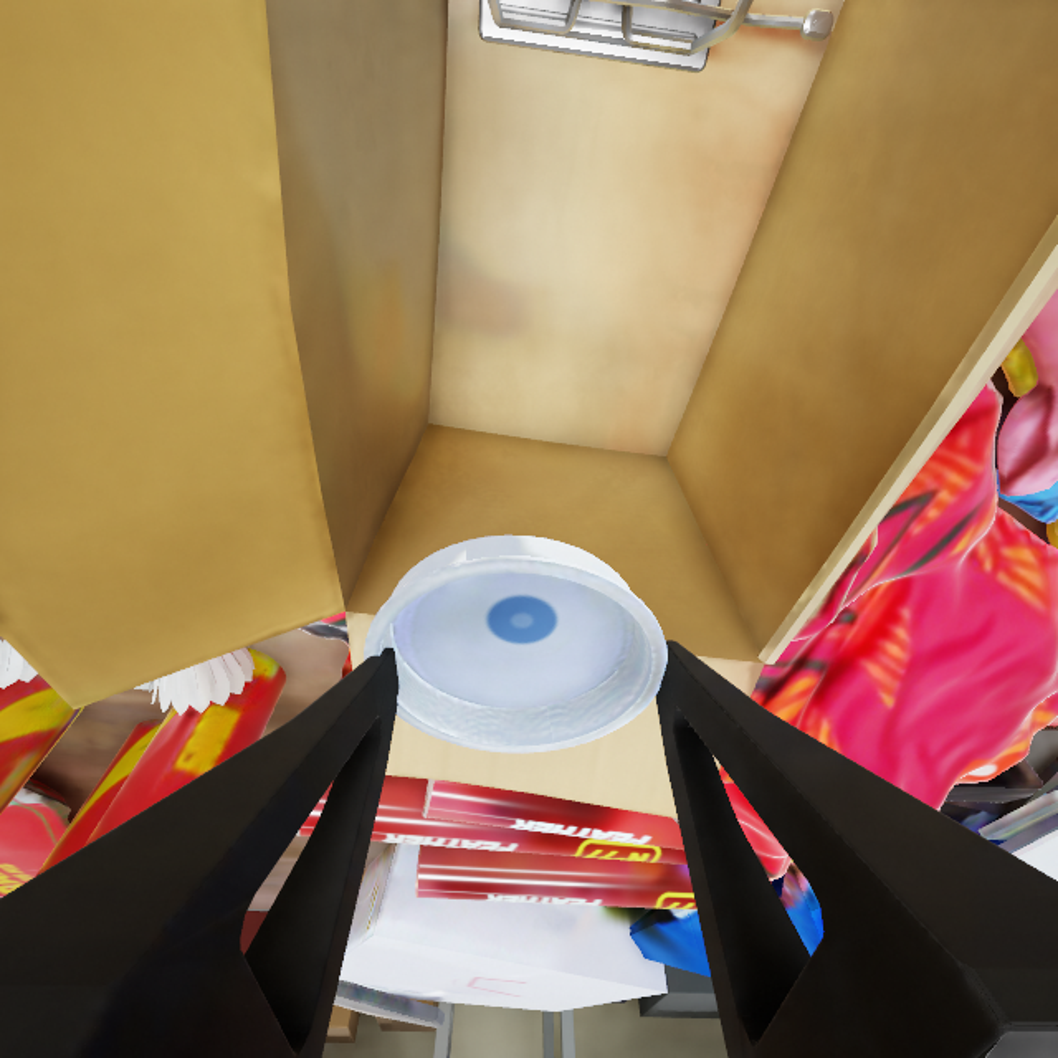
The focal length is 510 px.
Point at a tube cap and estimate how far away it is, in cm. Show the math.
Position in the image: (514, 620)
Endpoints: (365, 644), (666, 644)
Apparent size = 666 − 365 = 301 px
True size ≈ 6.2 cm
Distance = focal length × true size / apparent size = 510 × 6.2 / 301 = 10.5 cm
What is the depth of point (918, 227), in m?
0.133
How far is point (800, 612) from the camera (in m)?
0.155
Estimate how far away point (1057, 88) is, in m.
0.102
